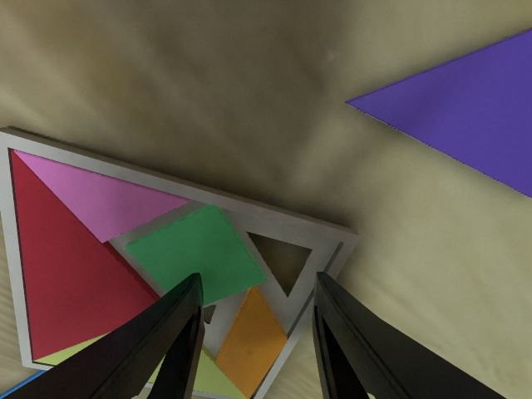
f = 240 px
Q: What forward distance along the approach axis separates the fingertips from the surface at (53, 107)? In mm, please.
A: 10 mm.
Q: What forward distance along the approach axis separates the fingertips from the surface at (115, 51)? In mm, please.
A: 9 mm.
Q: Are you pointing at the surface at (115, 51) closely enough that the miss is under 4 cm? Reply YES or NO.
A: NO.
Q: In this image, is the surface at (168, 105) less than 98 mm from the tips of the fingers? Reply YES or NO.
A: YES.
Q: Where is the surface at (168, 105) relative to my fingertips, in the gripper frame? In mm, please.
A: Left: 27 mm; up: 67 mm; forward: 10 mm.
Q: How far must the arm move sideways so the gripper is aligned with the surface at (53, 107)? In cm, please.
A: Left: 6.4 cm.
